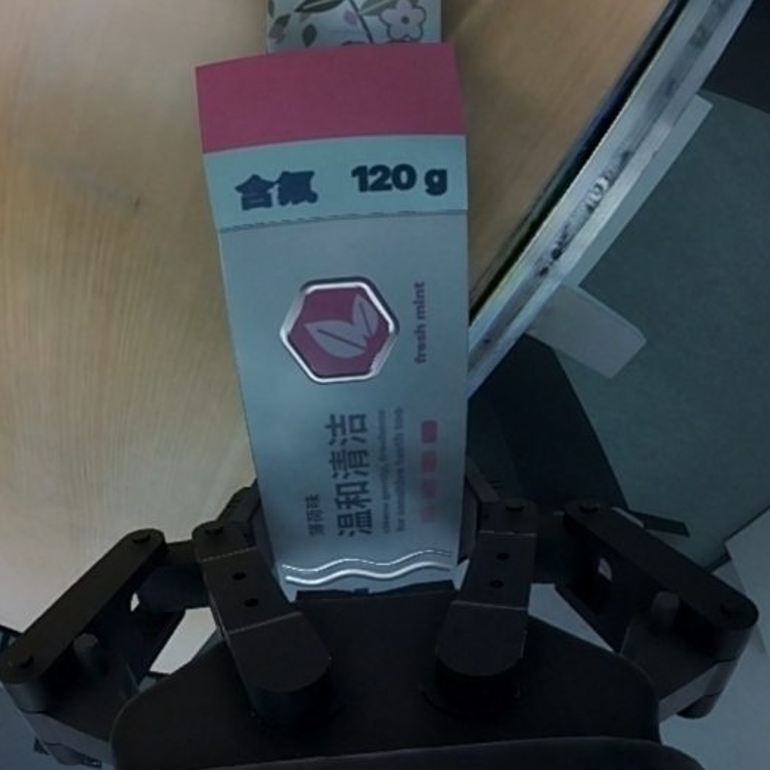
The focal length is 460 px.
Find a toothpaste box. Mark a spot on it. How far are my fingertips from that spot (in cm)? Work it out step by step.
Where the fingertips would meet: at (365, 494), depth ≈ 15.0 cm
Toothpaste box: at (325, 130), depth ≈ 8.6 cm
Ahead = object depth - fingertip depth = 8.6 - 15.0 = -6.4 cm
Right of the fingertips ≈ -1.0 cm
Down from the fingertips ≈ -9.0 cm
Straight-line distance = √(ahead² + right² + down²) = √((-6.4)² + (-1.0)² + (-9.0)²) = 11.1 cm
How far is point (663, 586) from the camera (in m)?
0.066
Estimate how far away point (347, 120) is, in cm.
8.5
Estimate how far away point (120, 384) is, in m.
0.198
